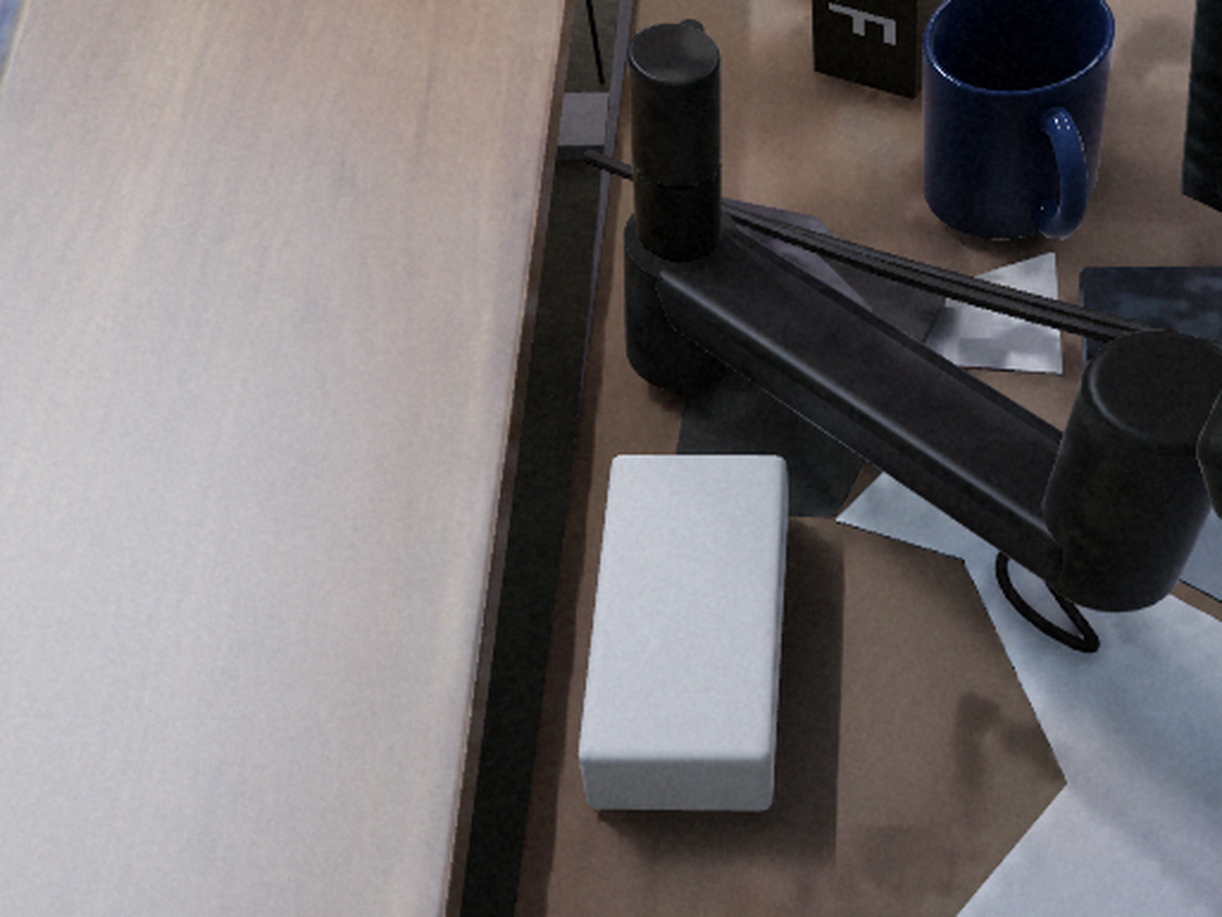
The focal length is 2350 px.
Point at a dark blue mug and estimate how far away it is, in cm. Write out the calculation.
Location: (982, 120)
Edge pixels: (922, 105), (1107, 105)
Span in pixels = 1107 - 922 = 185 px
True span ≈ 8.2 cm
Distance from the camera = focal length * true span / span in pixels = 2350 * 8.2 / 185 = 104.2 cm
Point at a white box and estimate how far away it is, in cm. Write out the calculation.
Location: (696, 596)
Edge pixels: (674, 809), (693, 455)
Span in pixels = sqrt((693 - 674)^2 + (809 - 455)^2) = 355 px
True span ≈ 14.5 cm
Distance from the camera = focal length * true span / span in pixels = 2350 * 14.5 / 355 = 96.0 cm
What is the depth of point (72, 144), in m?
1.063
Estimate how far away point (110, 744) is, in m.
0.866
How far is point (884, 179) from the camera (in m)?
1.105
